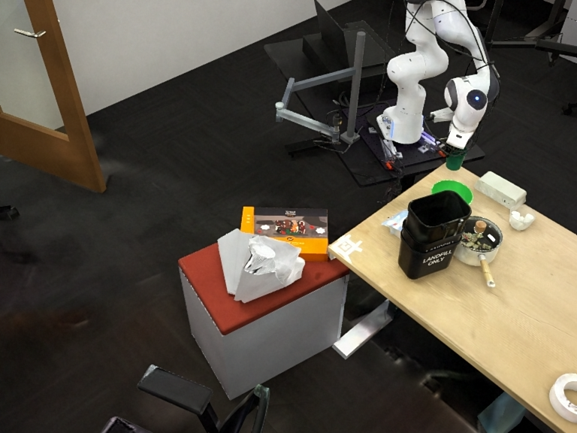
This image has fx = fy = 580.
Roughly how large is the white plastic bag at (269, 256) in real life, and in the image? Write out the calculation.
Actual size ~ 30.2 cm
Edges: (223, 271), (298, 247)
Size in the image = sqrt((298 - 223)**2 + (271 - 247)**2) = 79 px
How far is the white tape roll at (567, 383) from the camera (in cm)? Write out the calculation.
Actual size ~ 11.9 cm
Edges: (563, 375), (563, 417)
Size in the image = 417 - 375 = 42 px
Depth = focal length * actual size / size in the image = 580 * 11.9 / 42 = 164.3 cm
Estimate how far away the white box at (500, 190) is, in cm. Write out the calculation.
Actual size ~ 18.8 cm
Edges: (480, 178), (523, 203)
Size in the image = sqrt((523 - 480)**2 + (203 - 178)**2) = 50 px
Depth = focal length * actual size / size in the image = 580 * 18.8 / 50 = 218.1 cm
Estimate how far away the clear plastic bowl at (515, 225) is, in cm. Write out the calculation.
Actual size ~ 9.9 cm
Edges: (509, 217), (535, 217)
Size in the image = 535 - 509 = 26 px
Depth = focal length * actual size / size in the image = 580 * 9.9 / 26 = 220.8 cm
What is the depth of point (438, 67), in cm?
226.4
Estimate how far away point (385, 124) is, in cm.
255.3
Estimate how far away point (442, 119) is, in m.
2.06
